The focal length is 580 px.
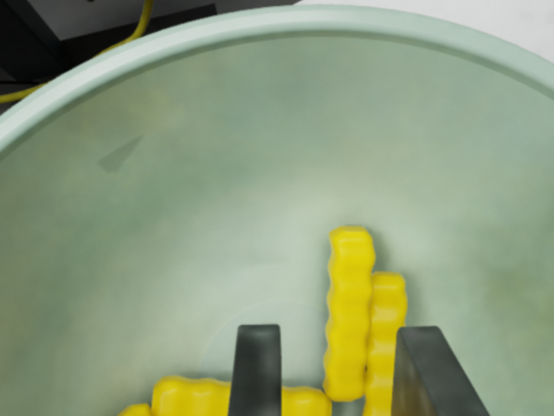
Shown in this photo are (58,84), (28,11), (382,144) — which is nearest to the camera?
(58,84)

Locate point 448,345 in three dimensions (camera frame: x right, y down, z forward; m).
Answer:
(0.027, 0.022, 0.093)

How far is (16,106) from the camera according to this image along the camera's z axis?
0.293ft

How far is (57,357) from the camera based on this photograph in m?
0.143

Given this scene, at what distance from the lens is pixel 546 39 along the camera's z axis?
194 mm

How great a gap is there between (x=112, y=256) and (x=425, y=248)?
8.4cm

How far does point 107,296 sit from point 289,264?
5.2 centimetres

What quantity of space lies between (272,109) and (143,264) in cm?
6.0

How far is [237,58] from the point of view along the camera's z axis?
0.330 feet

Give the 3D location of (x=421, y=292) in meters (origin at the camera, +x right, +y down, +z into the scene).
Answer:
(0.042, 0.024, 0.169)

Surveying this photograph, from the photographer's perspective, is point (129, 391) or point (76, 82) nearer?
point (76, 82)

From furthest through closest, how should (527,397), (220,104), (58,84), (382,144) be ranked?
(527,397) > (382,144) > (220,104) > (58,84)

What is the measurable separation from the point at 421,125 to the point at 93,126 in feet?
0.219

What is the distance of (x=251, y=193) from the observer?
6.12 inches

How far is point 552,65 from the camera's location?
100 mm

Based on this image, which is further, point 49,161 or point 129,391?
point 129,391

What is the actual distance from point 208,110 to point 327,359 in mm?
86

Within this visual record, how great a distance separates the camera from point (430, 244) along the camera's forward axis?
0.161 meters

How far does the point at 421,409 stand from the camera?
0.283 feet

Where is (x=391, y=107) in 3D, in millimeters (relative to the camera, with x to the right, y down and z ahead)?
(24, -21, 120)

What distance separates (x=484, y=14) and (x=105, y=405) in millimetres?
167

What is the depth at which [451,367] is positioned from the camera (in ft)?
0.288

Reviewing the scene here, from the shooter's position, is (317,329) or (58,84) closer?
(58,84)
